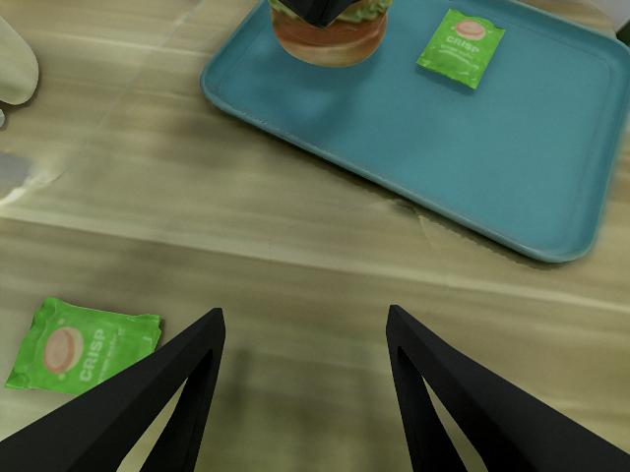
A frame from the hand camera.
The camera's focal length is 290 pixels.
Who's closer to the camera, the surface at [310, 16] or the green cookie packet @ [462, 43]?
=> Going with the surface at [310, 16].
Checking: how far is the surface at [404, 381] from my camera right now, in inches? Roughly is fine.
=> It's 4 inches away.
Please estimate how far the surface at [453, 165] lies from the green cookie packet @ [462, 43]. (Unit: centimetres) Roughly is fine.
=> That's roughly 10 centimetres.
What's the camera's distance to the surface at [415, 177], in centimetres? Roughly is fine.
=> 21 centimetres from the camera.
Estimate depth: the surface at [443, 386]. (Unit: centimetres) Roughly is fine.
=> About 7 centimetres.
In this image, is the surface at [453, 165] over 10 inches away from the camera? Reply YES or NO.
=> NO
